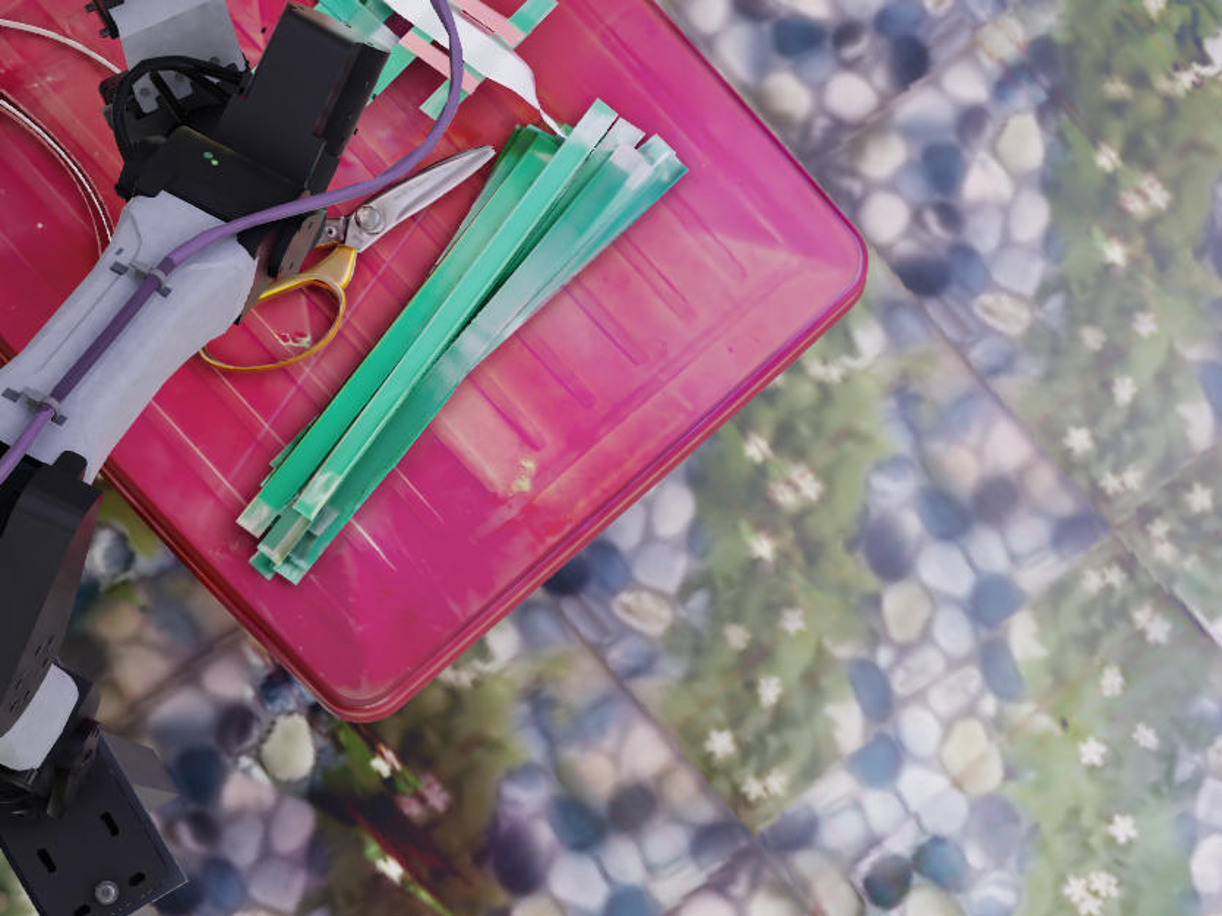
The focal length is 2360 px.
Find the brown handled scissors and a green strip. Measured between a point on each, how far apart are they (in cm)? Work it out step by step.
Brown handled scissors: at (370, 214), depth ≈ 142.5 cm
Green strip: at (600, 183), depth ≈ 144.6 cm
Difference in the image plane ≈ 13.9 cm
Depth difference = 144.6 − 142.5 = 2.1 cm
Total distance = √(difference in the image plane² + depth difference²) = √(13.9² + 2.1²) = 14.1 cm
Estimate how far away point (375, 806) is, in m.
1.889
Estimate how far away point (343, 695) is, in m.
1.397
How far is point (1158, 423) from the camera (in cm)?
202.5
